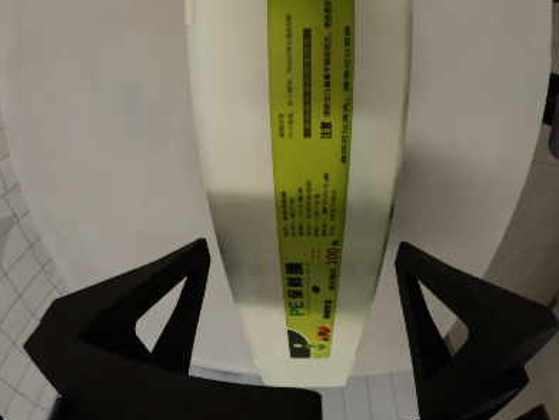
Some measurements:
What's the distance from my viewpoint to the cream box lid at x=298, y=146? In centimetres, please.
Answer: About 9.0 centimetres
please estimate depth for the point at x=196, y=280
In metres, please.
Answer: About 0.108 metres
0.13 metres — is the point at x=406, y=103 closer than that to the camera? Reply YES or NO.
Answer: YES
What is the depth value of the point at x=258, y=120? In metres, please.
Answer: About 0.086 metres
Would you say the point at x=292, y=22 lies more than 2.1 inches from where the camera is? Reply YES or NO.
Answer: YES
